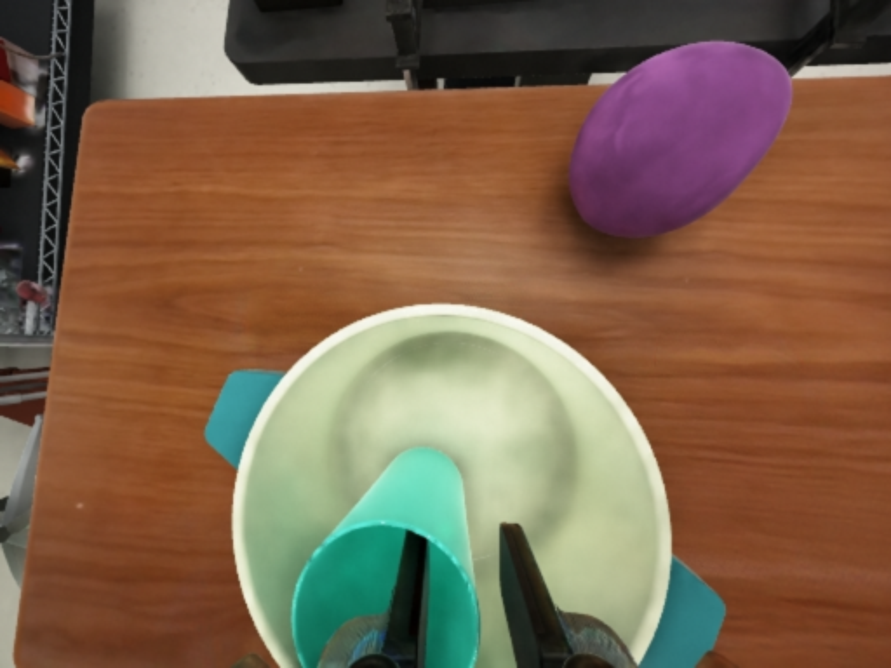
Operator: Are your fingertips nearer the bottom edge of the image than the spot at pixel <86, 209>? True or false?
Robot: True.
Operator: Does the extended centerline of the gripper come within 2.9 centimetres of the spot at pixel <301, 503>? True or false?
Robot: False.
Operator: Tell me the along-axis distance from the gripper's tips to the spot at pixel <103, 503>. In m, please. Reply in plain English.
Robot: In the pointing direction, the distance still to close between the jaws and the spot at pixel <103, 503> is 0.062 metres.
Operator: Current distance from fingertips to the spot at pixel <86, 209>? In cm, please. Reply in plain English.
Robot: The distance from the fingertips to the spot at pixel <86, 209> is 27.8 centimetres.
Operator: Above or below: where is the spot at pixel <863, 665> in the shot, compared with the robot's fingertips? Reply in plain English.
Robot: In the shot, the spot at pixel <863, 665> is below the robot's fingertips.
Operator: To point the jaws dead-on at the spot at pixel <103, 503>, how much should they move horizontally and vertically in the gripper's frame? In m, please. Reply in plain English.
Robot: The in-plane displacement from the gripper axis to the spot at pixel <103, 503> amounts to 0.198 metres left and 0.021 metres down.
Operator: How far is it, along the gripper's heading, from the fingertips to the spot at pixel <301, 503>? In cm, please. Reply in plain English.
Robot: Only counting the approach direction, the spot at pixel <301, 503> is forward of the fingertip plane by 1.8 centimetres.
